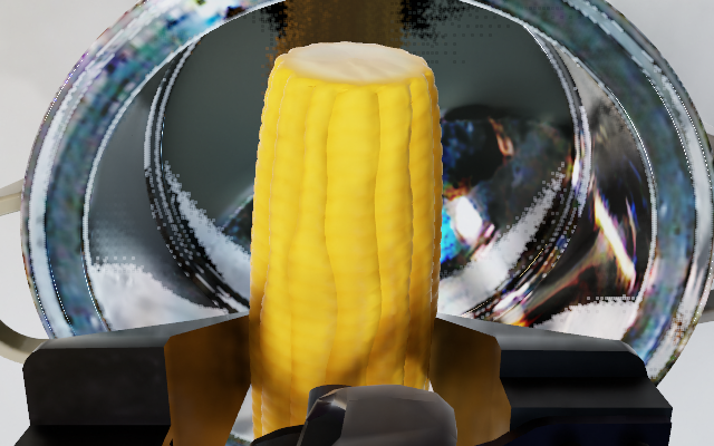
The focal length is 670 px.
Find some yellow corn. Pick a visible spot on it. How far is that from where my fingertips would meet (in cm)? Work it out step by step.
Where the fingertips would meet: at (342, 317), depth ≈ 21.2 cm
Yellow corn: at (365, 283), depth ≈ 15.6 cm
Ahead = object depth − fingertip depth = 15.6 − 21.2 = -5.6 cm
Right of the fingertips ≈ 0.7 cm
Down from the fingertips ≈ -1.6 cm
Straight-line distance = √(ahead² + right² + down²) = √((-5.6)² + 0.7² + (-1.6)²) = 5.9 cm
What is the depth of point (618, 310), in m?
0.266
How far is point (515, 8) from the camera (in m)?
0.195
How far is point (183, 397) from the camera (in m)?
0.145
